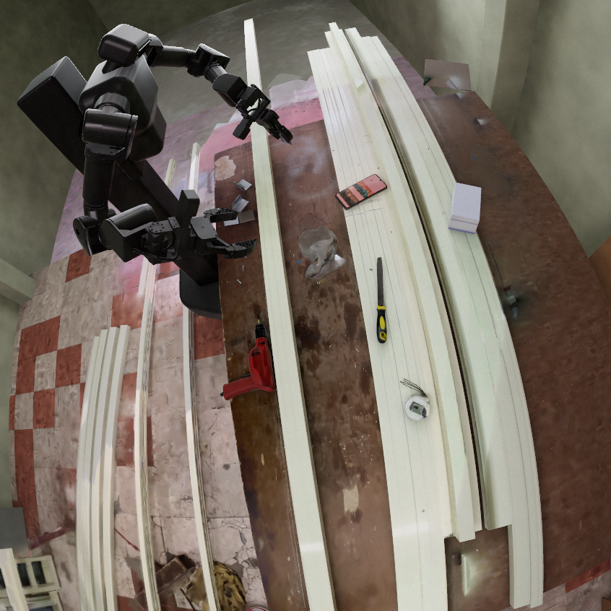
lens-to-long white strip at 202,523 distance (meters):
1.532
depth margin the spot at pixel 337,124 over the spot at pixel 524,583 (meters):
0.672
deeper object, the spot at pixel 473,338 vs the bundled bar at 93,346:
bundled bar at 93,346
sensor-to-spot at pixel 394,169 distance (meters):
1.030
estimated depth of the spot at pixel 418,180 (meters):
1.074
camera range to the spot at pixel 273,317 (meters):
1.008
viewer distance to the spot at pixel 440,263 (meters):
0.954
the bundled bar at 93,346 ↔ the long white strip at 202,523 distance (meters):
1.389
